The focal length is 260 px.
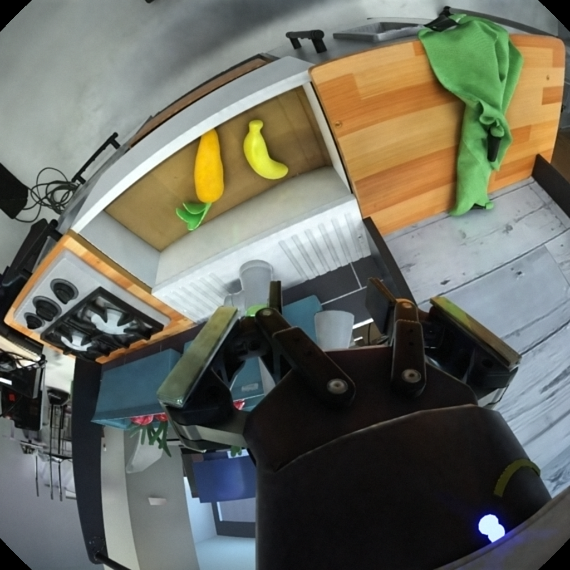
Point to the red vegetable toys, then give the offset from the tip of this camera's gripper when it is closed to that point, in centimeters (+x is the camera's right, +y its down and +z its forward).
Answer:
(163, 422), offset (-23.5, 23.4, 20.2)

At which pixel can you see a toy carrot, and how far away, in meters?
[208,176], 0.291 meters

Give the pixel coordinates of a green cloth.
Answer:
[482, 84]

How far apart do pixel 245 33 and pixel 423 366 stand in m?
0.803

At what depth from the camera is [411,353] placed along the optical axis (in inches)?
3.38

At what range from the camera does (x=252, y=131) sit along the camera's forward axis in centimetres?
26.9

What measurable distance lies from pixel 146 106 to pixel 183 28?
25.4 centimetres

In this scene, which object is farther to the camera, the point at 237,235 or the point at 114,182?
the point at 237,235

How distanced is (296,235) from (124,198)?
252 mm

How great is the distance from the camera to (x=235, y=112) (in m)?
0.203

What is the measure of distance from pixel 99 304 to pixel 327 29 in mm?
845

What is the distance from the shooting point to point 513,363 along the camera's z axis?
7.4 centimetres

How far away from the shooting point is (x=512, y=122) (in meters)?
0.206

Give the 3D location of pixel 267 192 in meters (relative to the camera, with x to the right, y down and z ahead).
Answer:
(-0.026, -0.138, 0.377)

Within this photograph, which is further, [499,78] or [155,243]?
[155,243]

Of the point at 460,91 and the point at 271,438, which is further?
the point at 460,91

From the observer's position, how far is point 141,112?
574mm

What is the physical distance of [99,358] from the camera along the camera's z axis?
0.518 meters

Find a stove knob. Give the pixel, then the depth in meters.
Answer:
(46, 312), 0.304 meters

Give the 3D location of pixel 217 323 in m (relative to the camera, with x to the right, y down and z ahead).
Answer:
(-0.029, 0.016, 0.109)

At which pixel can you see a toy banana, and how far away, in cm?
(263, 163), 30.1 cm

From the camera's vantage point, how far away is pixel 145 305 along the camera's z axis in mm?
378
